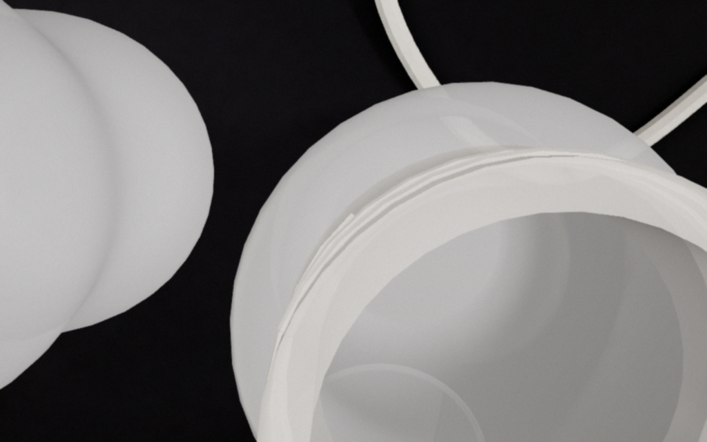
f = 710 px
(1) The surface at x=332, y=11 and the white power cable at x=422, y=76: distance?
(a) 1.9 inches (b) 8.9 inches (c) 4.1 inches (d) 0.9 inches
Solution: d
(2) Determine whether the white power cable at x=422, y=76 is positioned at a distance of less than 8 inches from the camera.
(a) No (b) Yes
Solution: b
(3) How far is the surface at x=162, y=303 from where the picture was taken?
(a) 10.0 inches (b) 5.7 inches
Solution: b
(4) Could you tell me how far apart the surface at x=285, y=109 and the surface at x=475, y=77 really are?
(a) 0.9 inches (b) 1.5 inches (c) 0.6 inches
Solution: b
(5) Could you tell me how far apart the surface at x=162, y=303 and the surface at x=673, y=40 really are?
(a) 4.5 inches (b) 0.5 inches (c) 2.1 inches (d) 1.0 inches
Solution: a
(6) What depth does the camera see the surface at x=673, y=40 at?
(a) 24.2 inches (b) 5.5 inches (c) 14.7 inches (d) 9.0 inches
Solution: b
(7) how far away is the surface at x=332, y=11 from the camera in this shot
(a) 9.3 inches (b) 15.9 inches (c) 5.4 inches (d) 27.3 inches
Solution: c
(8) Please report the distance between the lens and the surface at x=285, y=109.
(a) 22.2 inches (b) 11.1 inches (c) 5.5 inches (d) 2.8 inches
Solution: c
